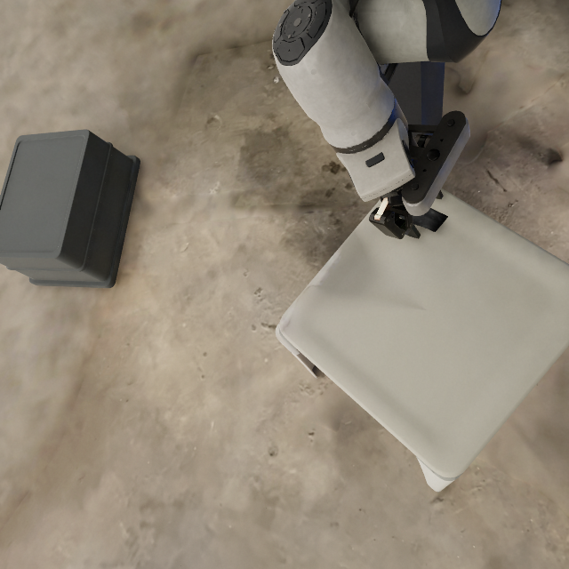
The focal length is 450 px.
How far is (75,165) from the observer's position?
4.031 feet

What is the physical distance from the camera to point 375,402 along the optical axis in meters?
0.63

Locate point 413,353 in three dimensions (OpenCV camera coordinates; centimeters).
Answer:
(18.3, 9.7, 63.8)

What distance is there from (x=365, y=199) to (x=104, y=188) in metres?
1.01

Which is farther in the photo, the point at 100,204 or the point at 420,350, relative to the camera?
the point at 100,204

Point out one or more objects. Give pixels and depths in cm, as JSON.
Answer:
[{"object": "upturned grey crate", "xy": [43, 196], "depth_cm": 123.3}, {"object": "white plastic stool", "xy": [430, 351], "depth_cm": 63.2}]

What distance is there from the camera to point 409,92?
2.871 feet

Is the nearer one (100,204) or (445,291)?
(445,291)

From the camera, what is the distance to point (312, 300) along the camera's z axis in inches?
27.53

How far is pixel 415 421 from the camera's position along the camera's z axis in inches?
24.09

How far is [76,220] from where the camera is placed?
3.943ft

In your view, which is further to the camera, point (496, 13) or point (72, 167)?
point (72, 167)

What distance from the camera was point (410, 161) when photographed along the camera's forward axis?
0.48 meters

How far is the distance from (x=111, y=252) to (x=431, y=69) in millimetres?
965

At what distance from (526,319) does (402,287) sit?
0.553 ft

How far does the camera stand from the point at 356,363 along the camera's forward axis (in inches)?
25.85

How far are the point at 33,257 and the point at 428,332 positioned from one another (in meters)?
1.02

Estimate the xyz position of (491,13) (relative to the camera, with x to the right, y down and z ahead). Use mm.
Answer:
(187, -245, 409)
